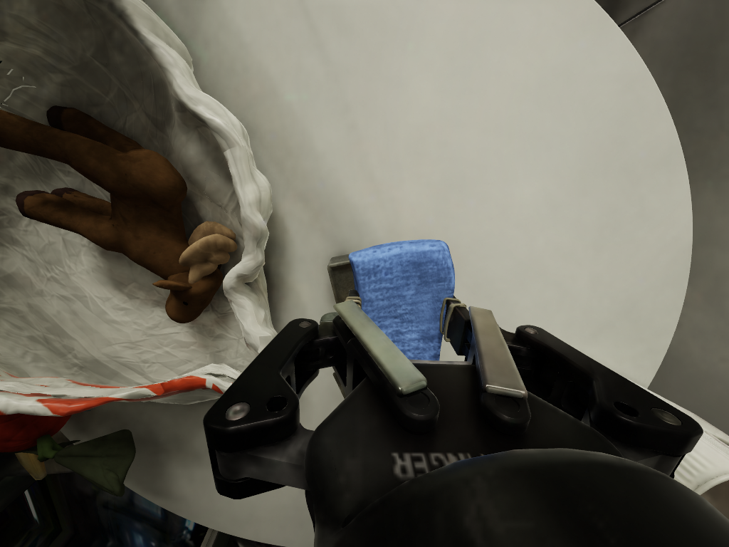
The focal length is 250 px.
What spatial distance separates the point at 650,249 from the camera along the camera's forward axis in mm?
299

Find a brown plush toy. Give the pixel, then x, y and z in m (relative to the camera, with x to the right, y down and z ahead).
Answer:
[164,243], at (-0.199, -0.030, 0.246)

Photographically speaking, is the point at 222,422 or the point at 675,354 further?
the point at 675,354

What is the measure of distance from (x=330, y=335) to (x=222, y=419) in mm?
55

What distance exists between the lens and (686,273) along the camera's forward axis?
0.310m

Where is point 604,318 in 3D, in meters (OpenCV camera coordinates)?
(0.320, 0.060, 0.329)

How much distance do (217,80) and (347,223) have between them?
0.183m

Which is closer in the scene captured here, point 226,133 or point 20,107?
point 226,133

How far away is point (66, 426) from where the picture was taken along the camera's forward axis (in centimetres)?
37.5

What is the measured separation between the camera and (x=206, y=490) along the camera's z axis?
0.427 m

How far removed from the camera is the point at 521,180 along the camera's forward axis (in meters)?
0.271

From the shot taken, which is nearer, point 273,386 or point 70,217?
point 273,386

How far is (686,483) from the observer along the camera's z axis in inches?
8.17

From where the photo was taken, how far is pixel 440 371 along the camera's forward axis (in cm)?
9.0

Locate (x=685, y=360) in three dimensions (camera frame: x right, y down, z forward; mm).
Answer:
(650, 176, 501)

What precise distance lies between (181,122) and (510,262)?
36.7 centimetres

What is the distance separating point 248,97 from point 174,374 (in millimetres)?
362

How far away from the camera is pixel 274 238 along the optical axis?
287mm
